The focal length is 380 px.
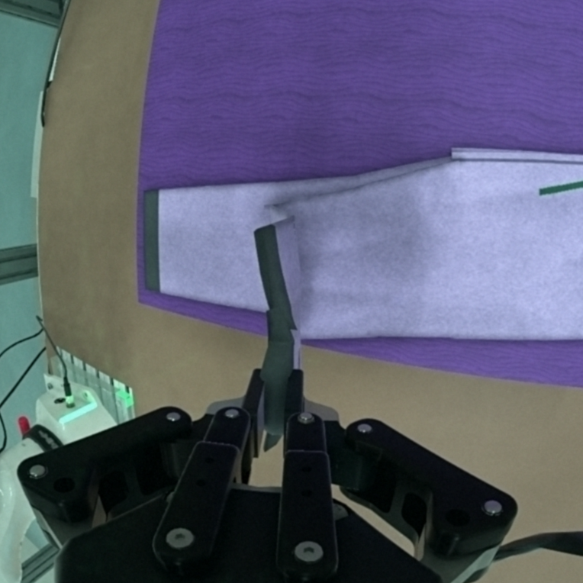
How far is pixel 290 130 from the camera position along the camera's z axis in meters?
0.30

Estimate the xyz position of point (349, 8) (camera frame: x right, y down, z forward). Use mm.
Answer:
(45, -236, 254)

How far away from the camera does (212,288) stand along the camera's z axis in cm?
36.3

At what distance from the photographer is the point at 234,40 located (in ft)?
0.98

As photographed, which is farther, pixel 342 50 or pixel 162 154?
pixel 162 154

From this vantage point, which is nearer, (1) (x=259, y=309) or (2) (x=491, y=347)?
(2) (x=491, y=347)

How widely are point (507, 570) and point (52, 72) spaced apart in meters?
1.14

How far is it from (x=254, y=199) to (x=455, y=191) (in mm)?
169

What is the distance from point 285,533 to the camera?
0.222 feet

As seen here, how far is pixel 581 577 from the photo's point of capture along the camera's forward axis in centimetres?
36.0

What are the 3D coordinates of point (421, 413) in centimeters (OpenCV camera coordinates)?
(14.5, 14.1, 40.1)

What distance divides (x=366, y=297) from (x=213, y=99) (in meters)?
0.23

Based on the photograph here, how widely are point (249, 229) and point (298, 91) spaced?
12.8 cm

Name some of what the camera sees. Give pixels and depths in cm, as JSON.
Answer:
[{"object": "cloth", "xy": [497, 230], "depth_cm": 24.8}]

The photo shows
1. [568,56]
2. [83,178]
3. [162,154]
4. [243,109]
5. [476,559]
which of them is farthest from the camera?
[83,178]

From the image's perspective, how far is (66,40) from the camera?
1.613ft

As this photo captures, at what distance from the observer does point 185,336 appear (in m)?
0.51

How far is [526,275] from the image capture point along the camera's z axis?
24.7 cm
